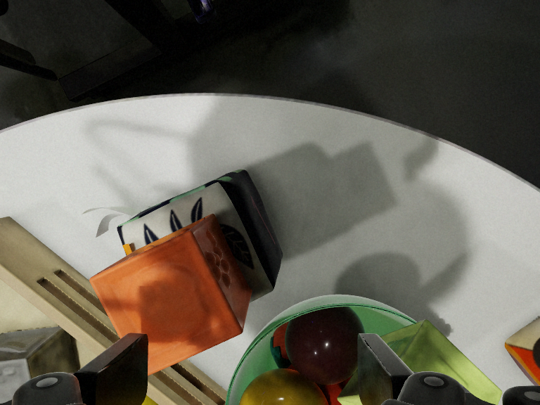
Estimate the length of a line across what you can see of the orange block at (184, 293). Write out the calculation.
Real span ≈ 7.2 cm
Edge pixels: (114, 328), (238, 267)
Apparent span = √((238 - 114)² + (328 - 267)²) = 138 px
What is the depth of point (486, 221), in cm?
29.1
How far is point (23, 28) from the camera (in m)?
1.003
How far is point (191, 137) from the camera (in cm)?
29.1
